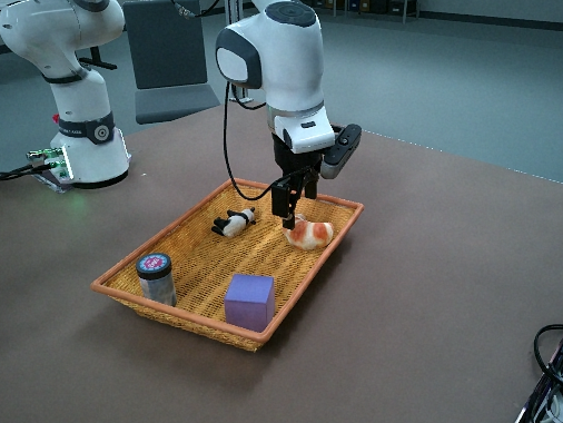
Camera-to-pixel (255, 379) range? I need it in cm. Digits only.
65.5
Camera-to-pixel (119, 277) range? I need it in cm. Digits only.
75.5
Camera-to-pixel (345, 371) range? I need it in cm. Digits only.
66.3
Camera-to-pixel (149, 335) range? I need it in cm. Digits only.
72.9
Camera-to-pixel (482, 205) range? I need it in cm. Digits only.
103.7
